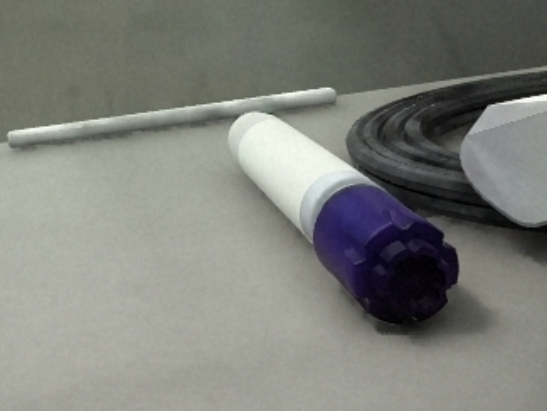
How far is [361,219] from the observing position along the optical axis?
0.171 meters

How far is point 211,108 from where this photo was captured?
358 millimetres

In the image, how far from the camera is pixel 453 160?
0.233 meters

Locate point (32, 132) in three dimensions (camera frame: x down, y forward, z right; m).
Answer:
(-0.027, 0.343, -0.088)

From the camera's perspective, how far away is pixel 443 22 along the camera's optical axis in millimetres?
997

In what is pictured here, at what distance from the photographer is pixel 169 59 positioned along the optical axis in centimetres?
92.9

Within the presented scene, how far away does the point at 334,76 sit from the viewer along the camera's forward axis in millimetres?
980

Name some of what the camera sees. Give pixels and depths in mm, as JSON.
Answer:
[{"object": "white straw", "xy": [204, 110], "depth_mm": 357}]

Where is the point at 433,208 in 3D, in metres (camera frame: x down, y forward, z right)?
(0.000, 0.225, 0.036)

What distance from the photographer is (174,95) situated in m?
0.939

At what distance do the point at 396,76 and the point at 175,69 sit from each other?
229mm

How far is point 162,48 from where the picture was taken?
0.924 m
